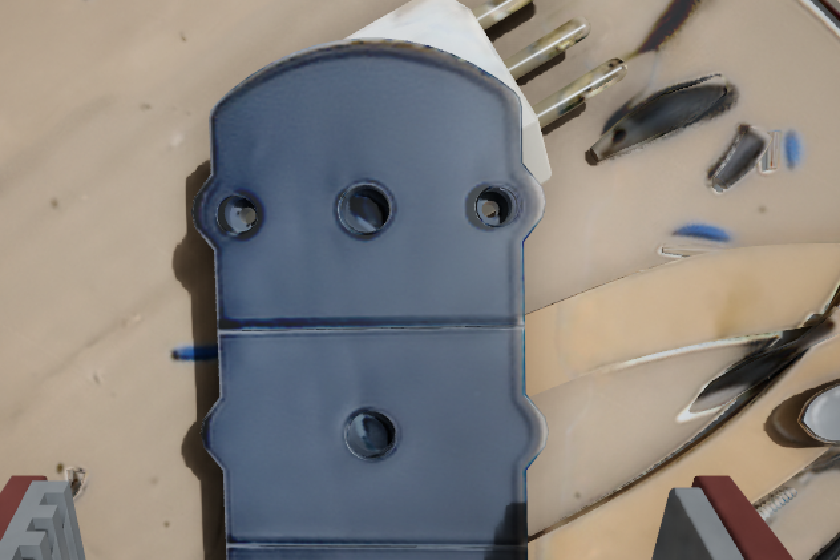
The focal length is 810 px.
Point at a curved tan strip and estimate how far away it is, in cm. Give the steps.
Location: (752, 290)
Edge pixels: (673, 260), (694, 344)
Span in the image = √((694 - 673)² + (344 - 260)²) = 87 px
Physical span ≈ 1.5 cm
Distance from the camera = focal length × physical span / span in the image = 810 × 1.5 / 87 = 14.0 cm
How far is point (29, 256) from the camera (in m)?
0.15
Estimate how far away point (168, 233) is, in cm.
14.7
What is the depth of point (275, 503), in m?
0.12
